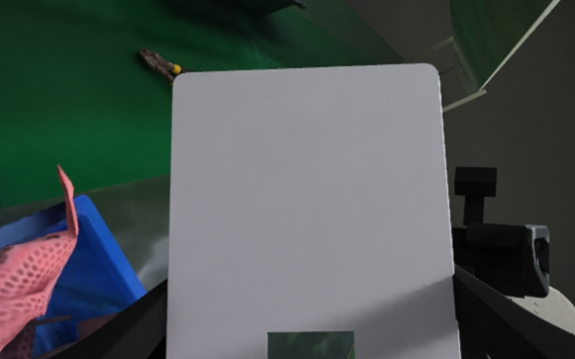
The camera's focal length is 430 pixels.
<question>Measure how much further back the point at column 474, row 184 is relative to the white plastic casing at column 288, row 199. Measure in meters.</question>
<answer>0.362m.</answer>
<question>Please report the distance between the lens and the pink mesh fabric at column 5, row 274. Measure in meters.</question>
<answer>0.184m.</answer>
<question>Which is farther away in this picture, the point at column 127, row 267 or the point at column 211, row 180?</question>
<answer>The point at column 127, row 267.</answer>
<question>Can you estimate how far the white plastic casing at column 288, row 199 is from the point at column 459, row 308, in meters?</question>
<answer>0.045m.</answer>
